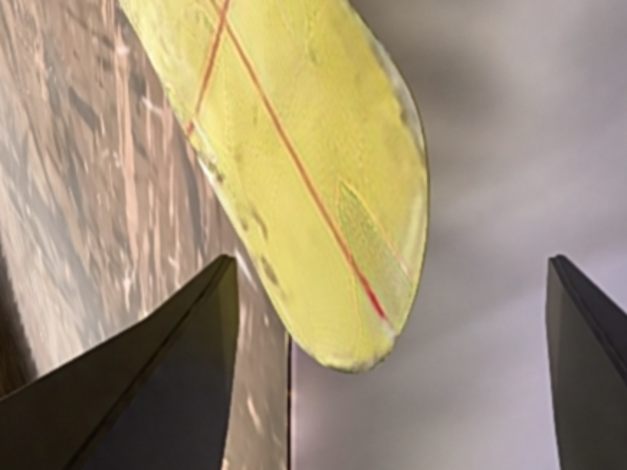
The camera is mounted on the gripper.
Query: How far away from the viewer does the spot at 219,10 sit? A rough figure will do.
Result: 20 cm
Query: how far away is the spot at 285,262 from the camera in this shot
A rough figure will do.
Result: 20 cm
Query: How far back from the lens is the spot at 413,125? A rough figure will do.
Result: 14 cm
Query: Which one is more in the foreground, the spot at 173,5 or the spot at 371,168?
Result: the spot at 371,168
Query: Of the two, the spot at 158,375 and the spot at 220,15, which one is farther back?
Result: the spot at 220,15
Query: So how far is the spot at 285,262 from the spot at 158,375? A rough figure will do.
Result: 9 cm
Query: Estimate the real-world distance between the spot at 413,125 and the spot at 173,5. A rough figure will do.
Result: 11 cm
